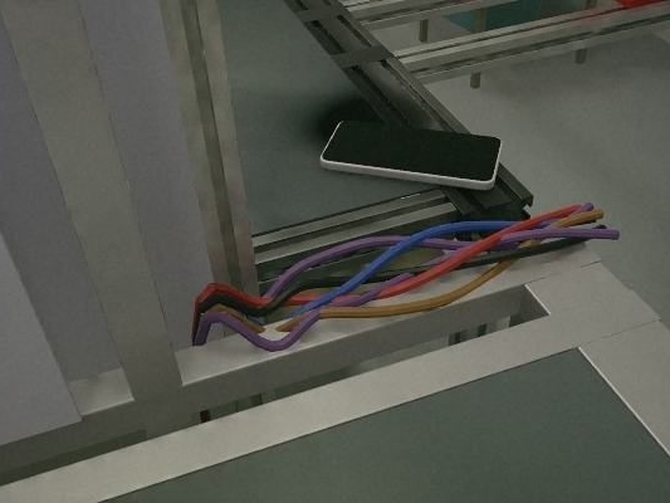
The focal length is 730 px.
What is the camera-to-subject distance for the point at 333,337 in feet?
1.500

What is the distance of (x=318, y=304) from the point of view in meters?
0.474

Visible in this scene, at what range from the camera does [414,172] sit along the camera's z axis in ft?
1.879

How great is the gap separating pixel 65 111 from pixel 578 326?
0.323m

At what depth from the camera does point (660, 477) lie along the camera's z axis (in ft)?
1.235

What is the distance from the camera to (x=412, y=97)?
70.0 centimetres

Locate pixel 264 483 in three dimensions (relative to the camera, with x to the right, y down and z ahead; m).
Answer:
(-0.037, 0.121, 0.381)

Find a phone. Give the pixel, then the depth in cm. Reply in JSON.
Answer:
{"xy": [401, 152], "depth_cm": 59.4}

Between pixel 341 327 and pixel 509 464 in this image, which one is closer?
pixel 509 464

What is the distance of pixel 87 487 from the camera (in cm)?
38.2

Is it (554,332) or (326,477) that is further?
(554,332)

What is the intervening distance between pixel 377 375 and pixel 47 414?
0.189 m

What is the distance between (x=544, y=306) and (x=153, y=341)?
246mm

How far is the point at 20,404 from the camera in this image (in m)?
0.389

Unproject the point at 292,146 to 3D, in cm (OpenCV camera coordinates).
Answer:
(-3.7, -9.0, 62.5)

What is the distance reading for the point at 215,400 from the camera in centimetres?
45.1

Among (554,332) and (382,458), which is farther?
(554,332)

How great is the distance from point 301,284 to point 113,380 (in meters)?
0.132
